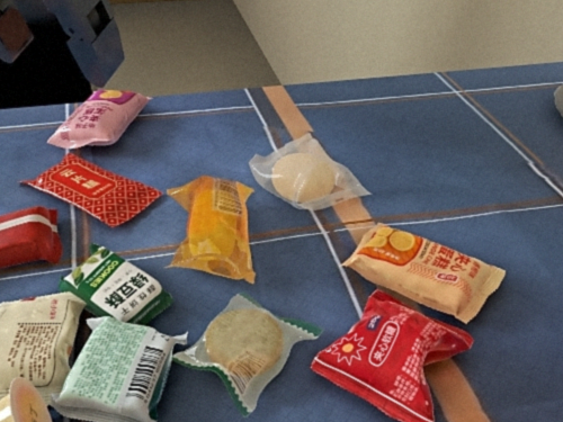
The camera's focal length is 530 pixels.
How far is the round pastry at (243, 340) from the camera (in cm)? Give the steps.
True size ≈ 5.5 cm
Edge pixels: (216, 316), (279, 372)
Size in pixels = √((279 − 216)² + (372 − 316)²) = 84 px
Depth = focal length × true size ÷ size in pixels = 530 × 5.5 ÷ 84 = 34.7 cm
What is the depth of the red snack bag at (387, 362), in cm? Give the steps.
True size ≈ 6.3 cm
Edge pixels: (368, 401), (414, 309)
Size in pixels = √((414 − 368)² + (401 − 309)²) = 103 px
Depth = focal length × true size ÷ size in pixels = 530 × 6.3 ÷ 103 = 32.4 cm
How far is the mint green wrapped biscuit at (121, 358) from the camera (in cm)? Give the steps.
True size ≈ 6.2 cm
Edge pixels: (98, 421), (135, 324)
Size in pixels = √((135 − 98)² + (421 − 324)²) = 104 px
Depth = focal length × true size ÷ size in pixels = 530 × 6.2 ÷ 104 = 31.6 cm
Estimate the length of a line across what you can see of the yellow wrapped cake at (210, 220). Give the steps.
True size ≈ 8.0 cm
Edge pixels: (209, 273), (212, 176)
Size in pixels = √((212 − 209)² + (273 − 176)²) = 97 px
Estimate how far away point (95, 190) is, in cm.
46.6
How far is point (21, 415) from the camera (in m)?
0.28
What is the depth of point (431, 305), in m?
0.38
